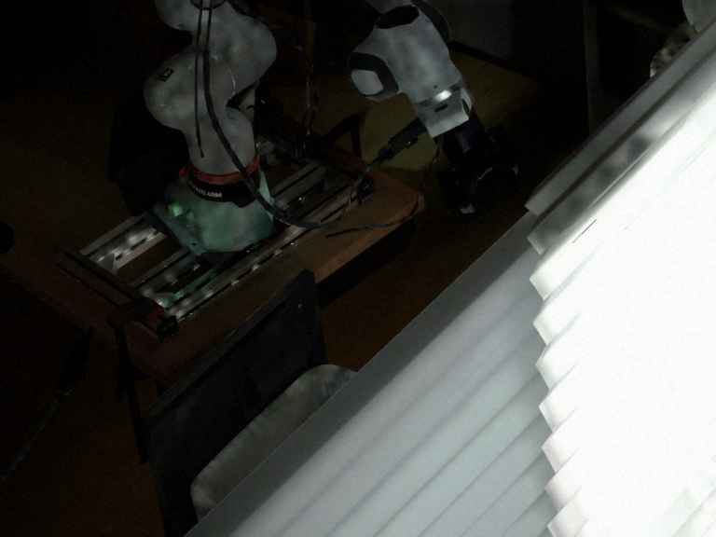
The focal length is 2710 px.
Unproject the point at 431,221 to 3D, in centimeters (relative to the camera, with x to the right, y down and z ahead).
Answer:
(15.8, -10.2, 585.7)

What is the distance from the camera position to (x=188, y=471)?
4303mm

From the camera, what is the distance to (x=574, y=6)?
5.864 meters

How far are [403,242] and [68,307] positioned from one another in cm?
61.6

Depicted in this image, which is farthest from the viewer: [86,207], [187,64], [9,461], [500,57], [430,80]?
[500,57]

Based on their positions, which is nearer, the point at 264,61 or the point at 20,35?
the point at 264,61

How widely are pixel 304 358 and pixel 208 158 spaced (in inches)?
14.46

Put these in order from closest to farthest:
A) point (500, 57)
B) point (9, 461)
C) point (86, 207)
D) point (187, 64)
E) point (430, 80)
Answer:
point (430, 80) → point (187, 64) → point (86, 207) → point (9, 461) → point (500, 57)

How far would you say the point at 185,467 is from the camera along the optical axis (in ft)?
14.078

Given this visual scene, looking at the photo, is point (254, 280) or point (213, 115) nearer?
point (213, 115)

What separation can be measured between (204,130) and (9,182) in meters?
0.589

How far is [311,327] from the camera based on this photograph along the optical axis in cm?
445.5

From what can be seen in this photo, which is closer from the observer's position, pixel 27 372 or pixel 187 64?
pixel 187 64

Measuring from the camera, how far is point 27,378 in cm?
558.9

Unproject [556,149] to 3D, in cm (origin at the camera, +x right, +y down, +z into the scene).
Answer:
(43.9, -26.4, 600.8)

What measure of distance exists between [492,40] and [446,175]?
2.056 meters

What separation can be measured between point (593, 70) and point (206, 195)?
1478 millimetres

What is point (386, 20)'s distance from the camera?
404.8 centimetres

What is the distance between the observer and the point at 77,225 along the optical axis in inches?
187.57

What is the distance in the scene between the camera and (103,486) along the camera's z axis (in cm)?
532.4

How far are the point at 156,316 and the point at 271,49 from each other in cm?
48.2

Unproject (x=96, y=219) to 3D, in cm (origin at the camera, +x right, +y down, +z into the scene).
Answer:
(-46.1, -8.6, 477.2)

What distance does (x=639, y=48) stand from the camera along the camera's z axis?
5.658 metres
